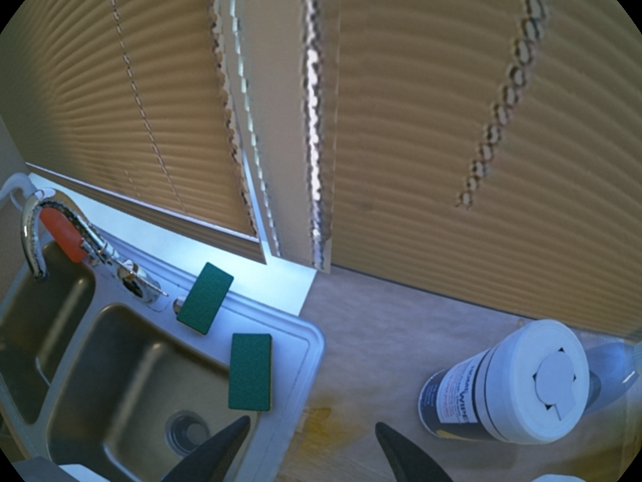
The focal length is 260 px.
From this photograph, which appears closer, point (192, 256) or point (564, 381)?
point (564, 381)

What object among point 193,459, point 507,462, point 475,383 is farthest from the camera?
point 507,462

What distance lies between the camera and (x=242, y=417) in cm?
13.8

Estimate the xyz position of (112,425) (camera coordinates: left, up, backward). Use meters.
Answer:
(0.484, -0.427, -0.365)

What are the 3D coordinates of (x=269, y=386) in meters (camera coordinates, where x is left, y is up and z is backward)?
(0.065, -0.184, -0.294)

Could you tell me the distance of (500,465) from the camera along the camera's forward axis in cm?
21.6

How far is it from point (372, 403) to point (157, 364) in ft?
1.62

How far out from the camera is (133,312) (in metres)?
0.36

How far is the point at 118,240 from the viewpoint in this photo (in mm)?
454

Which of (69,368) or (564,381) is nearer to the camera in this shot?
(564,381)

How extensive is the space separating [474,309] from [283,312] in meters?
0.31

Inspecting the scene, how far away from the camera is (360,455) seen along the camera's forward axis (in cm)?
25.4

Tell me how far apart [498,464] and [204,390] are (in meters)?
0.56

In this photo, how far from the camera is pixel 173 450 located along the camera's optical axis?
1.233 ft

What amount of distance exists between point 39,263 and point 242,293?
0.34m

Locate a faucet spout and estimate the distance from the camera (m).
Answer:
[41, 203], 0.217 m

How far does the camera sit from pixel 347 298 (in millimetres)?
393

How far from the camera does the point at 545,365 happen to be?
13.2 centimetres

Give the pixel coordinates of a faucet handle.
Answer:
(131,277)
